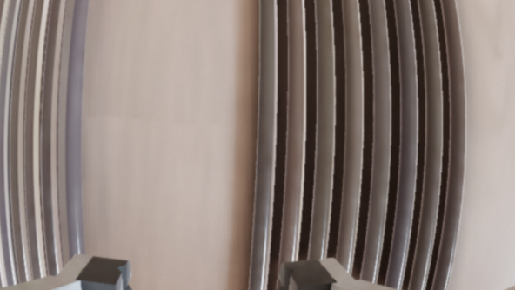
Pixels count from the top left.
Q: Left or right of the gripper: the surface at x=261, y=275?
A: Right
Q: Gripper needs to go left or right to reach the thin rod at x=33, y=207?
A: Left
